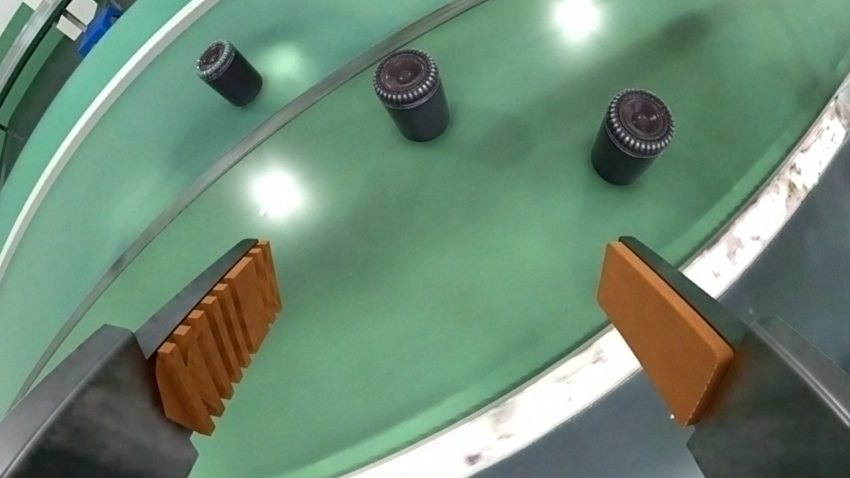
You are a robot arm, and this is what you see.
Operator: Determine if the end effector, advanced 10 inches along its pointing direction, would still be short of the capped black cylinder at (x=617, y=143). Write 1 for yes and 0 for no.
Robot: 0
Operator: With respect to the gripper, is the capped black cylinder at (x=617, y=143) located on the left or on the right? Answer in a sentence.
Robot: Relative to the end effector, the capped black cylinder at (x=617, y=143) falls on the right.
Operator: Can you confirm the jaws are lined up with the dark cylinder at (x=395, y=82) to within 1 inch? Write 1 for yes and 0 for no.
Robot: 0
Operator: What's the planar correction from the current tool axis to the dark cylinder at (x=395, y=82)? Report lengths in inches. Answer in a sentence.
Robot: In the gripper's own frame, pointing the fingers straight at the dark cylinder at (x=395, y=82) calls for a shift of 1.3 inches to the left and 1.7 inches up.
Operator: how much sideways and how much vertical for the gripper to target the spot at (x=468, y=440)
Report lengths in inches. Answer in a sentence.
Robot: For the TCP to aim directly at the spot at (x=468, y=440), the required in-plane correction is 1.2 inches to the right and 9.4 inches down.
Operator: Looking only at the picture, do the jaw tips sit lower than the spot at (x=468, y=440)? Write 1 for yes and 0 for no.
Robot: 0.
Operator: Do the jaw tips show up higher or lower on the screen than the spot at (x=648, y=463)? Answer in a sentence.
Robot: In the photo, the jaw tips appear higher than the spot at (x=648, y=463).
